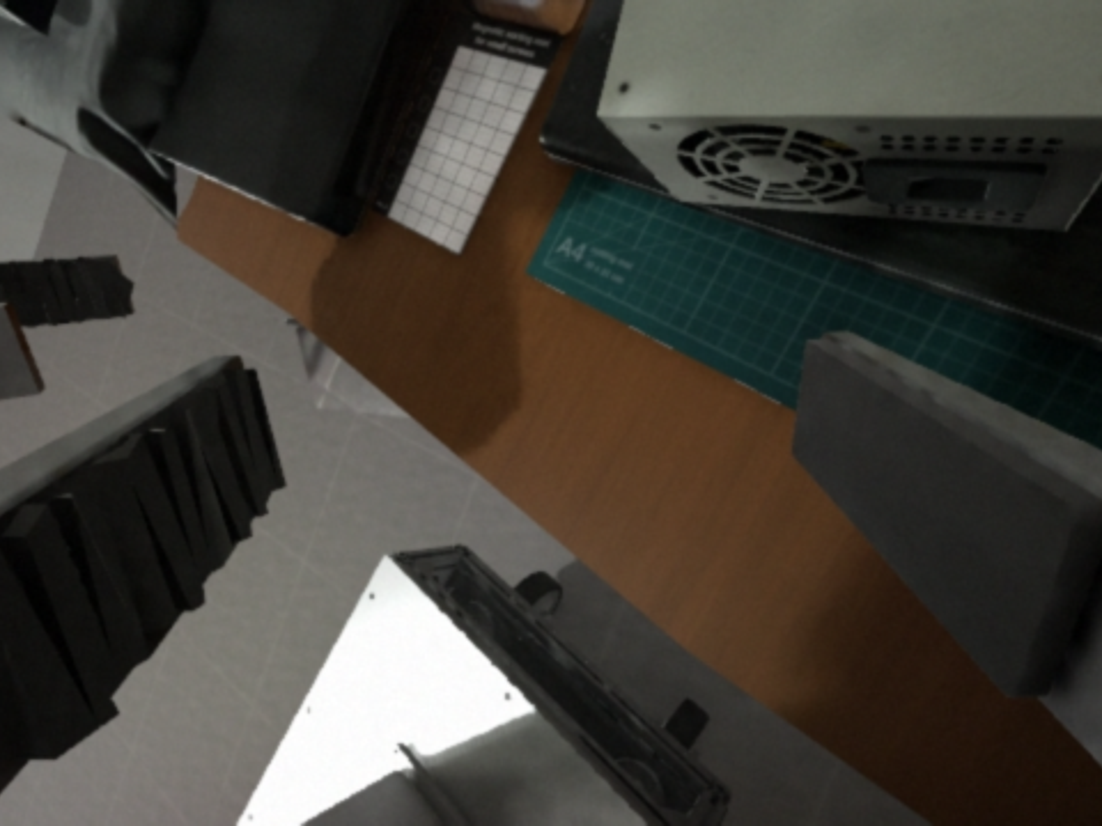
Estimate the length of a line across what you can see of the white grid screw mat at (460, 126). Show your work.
True span ≈ 15.0 cm
Opposite edges: (413, 231), (508, 23)
Span in the image = √((508 − 413)² + (231 − 23)²) = 229 px
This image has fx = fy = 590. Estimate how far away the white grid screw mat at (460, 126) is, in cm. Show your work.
Depth = focal length × true span ÷ span in the image = 590 × 15.0 ÷ 229 = 38.6 cm
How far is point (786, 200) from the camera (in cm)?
26.2
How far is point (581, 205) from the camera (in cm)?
34.6
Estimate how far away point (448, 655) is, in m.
0.74
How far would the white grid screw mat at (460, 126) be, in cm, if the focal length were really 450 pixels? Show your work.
Depth = focal length × true span ÷ span in the image = 450 × 15.0 ÷ 229 = 29.5 cm
